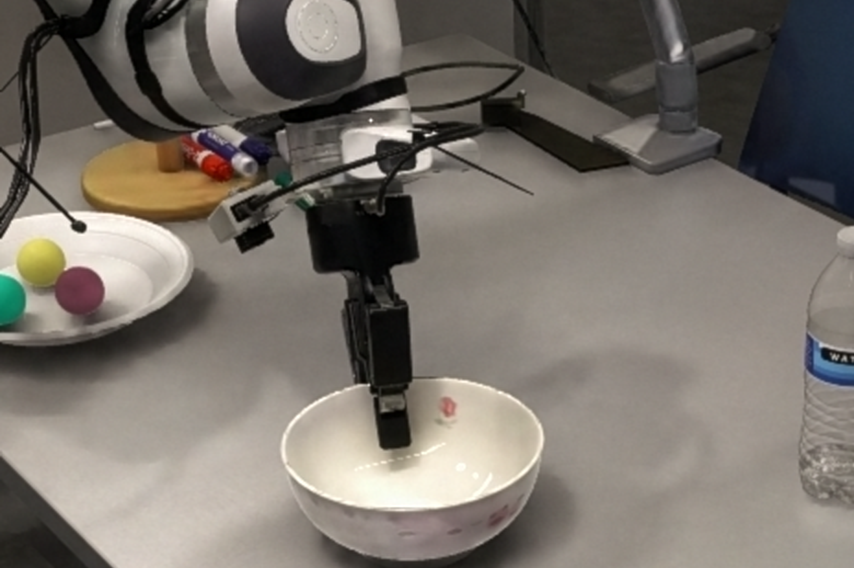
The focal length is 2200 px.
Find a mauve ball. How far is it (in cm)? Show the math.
Location: (74, 291)
Edge pixels: (53, 291), (104, 291)
Span in the image = 104 - 53 = 51 px
Physical span ≈ 4.0 cm
Distance from the camera = focal length × physical span / span in the image = 2200 × 4.0 / 51 = 172.5 cm
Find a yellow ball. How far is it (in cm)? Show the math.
Location: (34, 269)
Edge pixels: (17, 262), (65, 262)
Span in the image = 65 - 17 = 48 px
Physical span ≈ 3.9 cm
Distance from the camera = focal length × physical span / span in the image = 2200 × 3.9 / 48 = 178.8 cm
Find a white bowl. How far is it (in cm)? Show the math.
Location: (472, 456)
Edge pixels: (287, 473), (536, 473)
Span in the image = 536 - 287 = 249 px
Physical span ≈ 17.5 cm
Distance from the camera = focal length × physical span / span in the image = 2200 × 17.5 / 249 = 154.6 cm
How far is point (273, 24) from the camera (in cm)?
140.3
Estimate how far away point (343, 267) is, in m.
1.511
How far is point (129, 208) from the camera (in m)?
1.946
